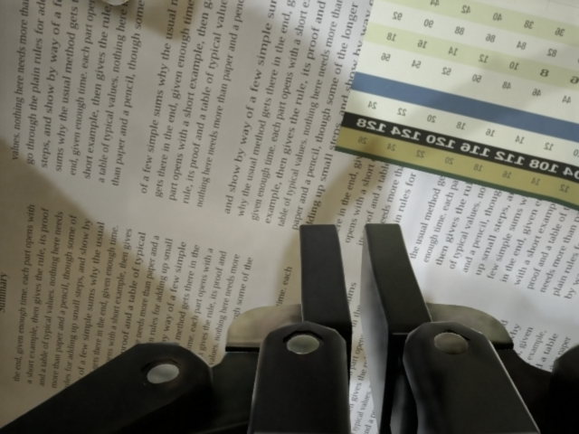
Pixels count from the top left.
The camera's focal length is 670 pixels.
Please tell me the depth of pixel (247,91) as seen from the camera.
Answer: 18.6 cm
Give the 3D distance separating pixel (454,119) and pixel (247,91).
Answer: 5.8 cm
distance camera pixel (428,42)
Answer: 17.8 cm
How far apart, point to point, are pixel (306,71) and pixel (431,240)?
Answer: 6.4 cm
